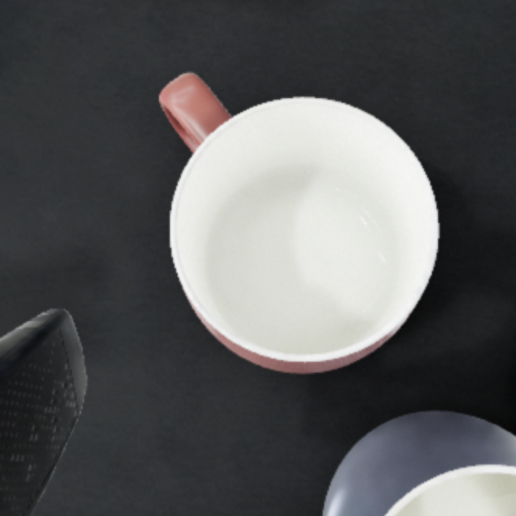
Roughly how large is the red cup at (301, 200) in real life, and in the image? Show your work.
True size ≈ 8.4 cm
Edge pixels: (294, 98), (315, 372)
Apparent size = √((315 − 294)² + (372 − 98)²) = 275 px
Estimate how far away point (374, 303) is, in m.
0.244
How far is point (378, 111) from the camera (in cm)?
26.2
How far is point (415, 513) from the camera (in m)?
0.235
